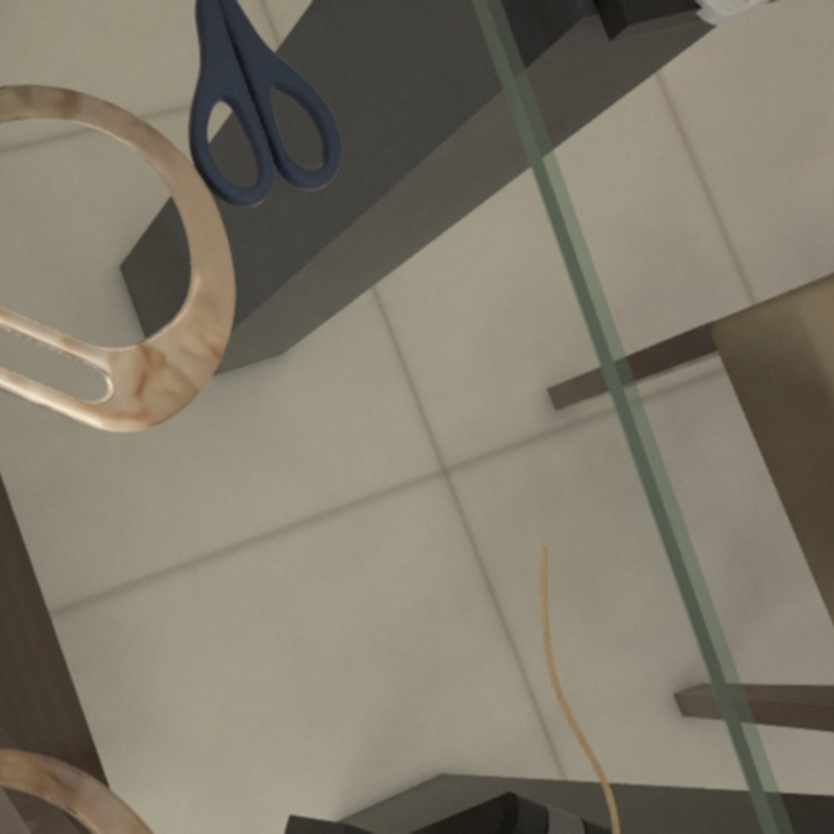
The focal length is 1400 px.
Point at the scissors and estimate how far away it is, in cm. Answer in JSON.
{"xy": [238, 83], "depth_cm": 62.0}
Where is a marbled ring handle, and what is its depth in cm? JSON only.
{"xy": [191, 342], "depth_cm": 58.9}
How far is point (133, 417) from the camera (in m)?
0.576
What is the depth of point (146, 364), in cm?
58.2
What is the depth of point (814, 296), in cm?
114.1
